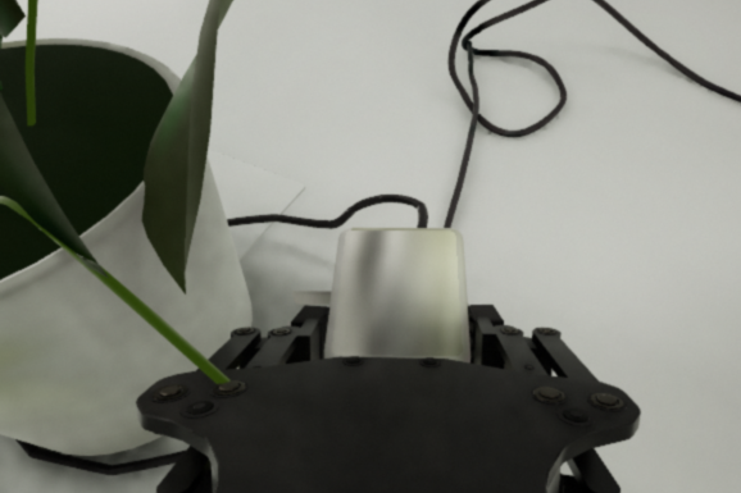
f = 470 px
- the black cable located at (x=421, y=213) separation from fingertips (m): 0.07
